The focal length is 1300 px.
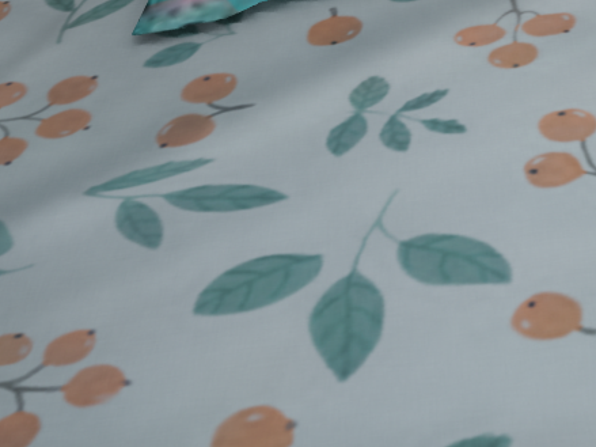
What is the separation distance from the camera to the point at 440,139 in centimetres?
50.6

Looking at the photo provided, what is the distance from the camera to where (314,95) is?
54.9 cm

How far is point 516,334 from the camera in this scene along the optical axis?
41.4cm

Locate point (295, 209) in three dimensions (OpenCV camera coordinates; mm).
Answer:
(-1, -5, 491)

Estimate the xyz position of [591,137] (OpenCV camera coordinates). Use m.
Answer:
(0.111, -0.033, 0.485)

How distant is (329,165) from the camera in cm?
50.9

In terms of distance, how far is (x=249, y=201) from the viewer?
50.1 cm

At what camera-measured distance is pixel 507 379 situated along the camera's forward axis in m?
0.40

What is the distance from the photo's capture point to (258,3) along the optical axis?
0.62 m

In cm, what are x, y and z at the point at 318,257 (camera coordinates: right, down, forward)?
(0.8, 1.2, 46.6)

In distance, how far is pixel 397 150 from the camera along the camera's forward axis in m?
0.51

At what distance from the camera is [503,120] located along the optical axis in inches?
19.94
